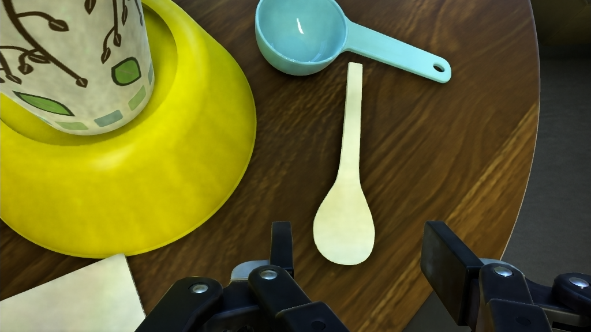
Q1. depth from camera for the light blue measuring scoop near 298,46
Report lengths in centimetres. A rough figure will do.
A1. 30

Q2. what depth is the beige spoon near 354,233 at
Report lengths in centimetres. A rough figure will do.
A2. 26

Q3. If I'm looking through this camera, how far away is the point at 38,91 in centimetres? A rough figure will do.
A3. 15

